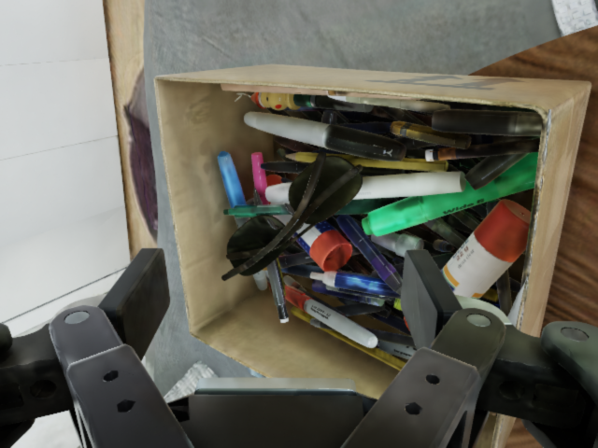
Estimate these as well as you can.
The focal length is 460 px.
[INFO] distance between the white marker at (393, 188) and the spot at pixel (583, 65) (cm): 12.0
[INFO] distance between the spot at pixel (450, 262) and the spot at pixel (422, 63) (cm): 58.4
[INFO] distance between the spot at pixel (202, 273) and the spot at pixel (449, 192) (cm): 19.7
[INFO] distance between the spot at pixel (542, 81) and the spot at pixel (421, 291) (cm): 17.9
